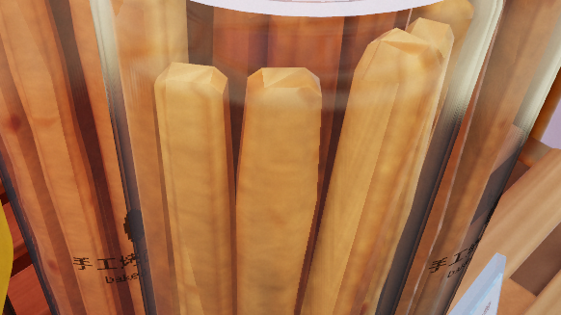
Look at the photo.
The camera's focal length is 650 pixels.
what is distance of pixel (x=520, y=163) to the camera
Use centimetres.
34.3 centimeters
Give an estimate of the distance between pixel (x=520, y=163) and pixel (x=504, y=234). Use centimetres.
7.3 centimeters
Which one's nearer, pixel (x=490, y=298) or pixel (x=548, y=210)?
pixel (x=490, y=298)
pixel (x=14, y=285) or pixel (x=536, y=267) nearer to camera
pixel (x=14, y=285)
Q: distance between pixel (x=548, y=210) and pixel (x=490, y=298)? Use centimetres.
12.2 centimeters
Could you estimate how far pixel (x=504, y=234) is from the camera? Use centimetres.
28.2 centimeters
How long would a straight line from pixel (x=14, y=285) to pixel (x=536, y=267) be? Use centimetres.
22.3 centimeters
